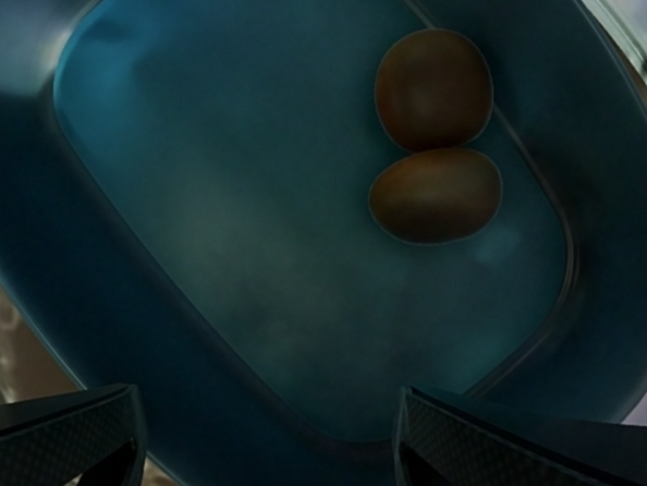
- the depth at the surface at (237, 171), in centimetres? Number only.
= 12.5
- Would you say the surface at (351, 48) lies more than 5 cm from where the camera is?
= yes
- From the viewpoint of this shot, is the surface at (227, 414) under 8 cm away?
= no
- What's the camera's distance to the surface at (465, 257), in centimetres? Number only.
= 13.5
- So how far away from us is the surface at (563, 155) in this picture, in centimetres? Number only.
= 11.7
